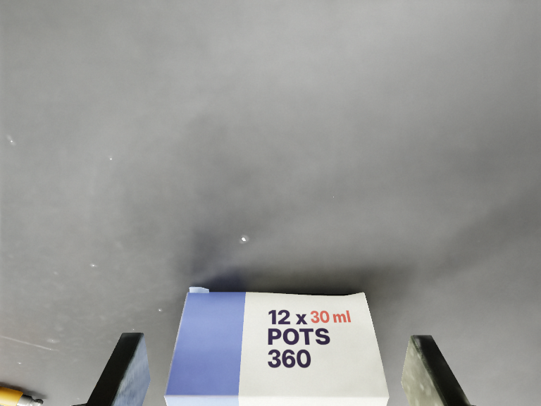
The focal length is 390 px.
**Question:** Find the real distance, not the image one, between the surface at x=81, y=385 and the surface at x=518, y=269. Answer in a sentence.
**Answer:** The distance from the surface at x=81, y=385 to the surface at x=518, y=269 is 0.212 m.

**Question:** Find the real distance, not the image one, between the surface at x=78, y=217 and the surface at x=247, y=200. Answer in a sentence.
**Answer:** The distance from the surface at x=78, y=217 to the surface at x=247, y=200 is 0.059 m.

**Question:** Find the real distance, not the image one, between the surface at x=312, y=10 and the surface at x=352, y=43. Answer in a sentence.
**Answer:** The distance from the surface at x=312, y=10 to the surface at x=352, y=43 is 0.013 m.

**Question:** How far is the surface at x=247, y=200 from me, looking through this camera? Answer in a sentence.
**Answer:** Measured from the camera, the surface at x=247, y=200 is 0.129 m away.

